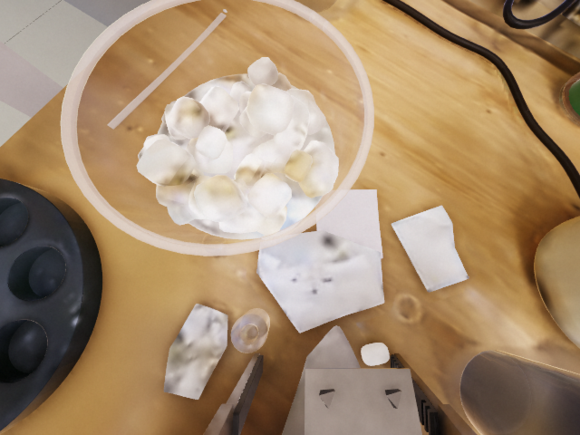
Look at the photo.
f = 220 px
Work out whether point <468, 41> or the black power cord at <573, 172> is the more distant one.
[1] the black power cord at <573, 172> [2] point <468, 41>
[2] point <468, 41>
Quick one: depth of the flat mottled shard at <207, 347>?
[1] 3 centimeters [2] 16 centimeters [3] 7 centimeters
[2] 16 centimeters
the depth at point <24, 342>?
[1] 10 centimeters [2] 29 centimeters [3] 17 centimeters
[3] 17 centimeters
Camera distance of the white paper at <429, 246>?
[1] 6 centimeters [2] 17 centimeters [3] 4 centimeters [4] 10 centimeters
[2] 17 centimeters
